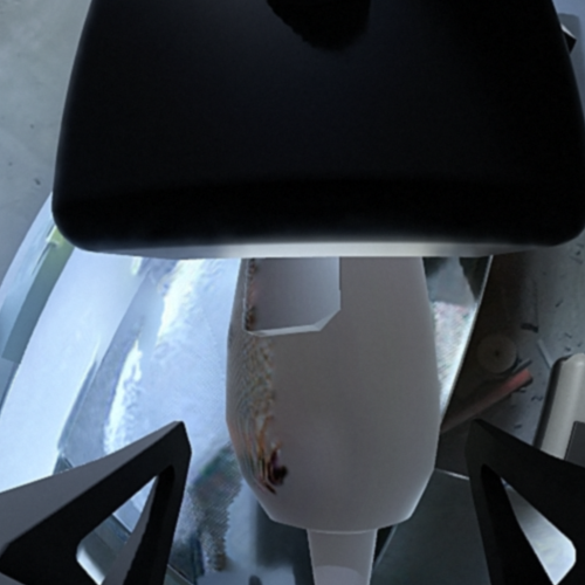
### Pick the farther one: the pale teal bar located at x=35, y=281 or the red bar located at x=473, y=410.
red bar

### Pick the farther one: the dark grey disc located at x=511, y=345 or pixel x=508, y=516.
dark grey disc located at x=511, y=345

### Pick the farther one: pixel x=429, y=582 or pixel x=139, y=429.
pixel x=139, y=429

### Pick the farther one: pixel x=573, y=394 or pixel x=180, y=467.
pixel x=573, y=394

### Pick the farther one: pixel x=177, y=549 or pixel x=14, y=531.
pixel x=177, y=549

